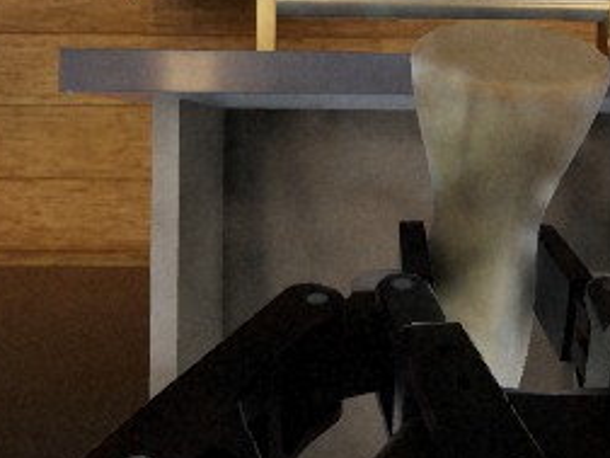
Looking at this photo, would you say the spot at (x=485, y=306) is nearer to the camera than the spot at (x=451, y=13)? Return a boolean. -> true
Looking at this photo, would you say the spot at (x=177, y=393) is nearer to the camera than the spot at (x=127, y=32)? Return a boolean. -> true
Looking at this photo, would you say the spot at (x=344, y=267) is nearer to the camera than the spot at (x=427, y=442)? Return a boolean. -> false
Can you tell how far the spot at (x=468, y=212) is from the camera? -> about 131 mm
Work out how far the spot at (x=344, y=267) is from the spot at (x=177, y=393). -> about 261 mm
